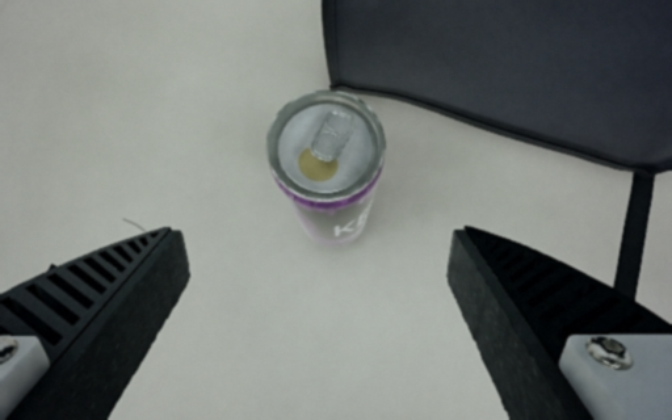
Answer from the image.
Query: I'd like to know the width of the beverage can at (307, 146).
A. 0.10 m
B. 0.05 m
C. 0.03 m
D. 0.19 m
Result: B
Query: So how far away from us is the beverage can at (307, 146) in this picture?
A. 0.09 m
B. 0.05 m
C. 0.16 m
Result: C
